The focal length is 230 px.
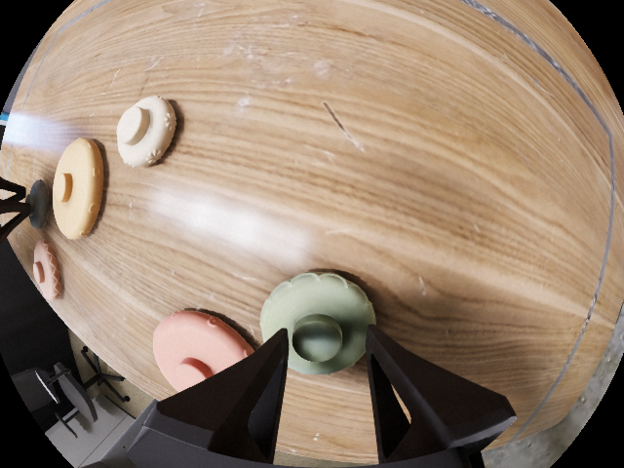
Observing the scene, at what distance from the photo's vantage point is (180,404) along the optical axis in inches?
1.49

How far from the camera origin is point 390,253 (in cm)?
12.8

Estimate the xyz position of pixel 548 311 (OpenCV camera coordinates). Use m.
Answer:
(0.223, 0.073, 0.125)

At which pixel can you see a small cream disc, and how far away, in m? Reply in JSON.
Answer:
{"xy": [144, 127], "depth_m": 0.107}

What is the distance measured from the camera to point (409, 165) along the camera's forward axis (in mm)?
123

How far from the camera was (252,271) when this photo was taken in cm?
13.3

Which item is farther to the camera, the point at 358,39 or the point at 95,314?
the point at 95,314

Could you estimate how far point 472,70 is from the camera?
113 millimetres

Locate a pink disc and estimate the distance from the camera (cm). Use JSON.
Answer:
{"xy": [57, 284], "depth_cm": 13.8}

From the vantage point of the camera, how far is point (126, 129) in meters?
0.102

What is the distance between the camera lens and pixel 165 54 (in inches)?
4.81

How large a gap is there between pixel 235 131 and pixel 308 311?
113 millimetres

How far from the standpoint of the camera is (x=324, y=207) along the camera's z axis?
5.02 inches

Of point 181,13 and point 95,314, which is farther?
point 95,314

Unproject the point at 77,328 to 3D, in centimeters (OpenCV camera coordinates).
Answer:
(-27.6, 11.1, 15.2)

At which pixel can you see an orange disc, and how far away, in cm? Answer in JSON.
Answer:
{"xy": [77, 183], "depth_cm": 11.7}

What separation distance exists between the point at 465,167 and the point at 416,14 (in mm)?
135

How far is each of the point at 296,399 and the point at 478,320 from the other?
146 millimetres

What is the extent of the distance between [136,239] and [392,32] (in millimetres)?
242
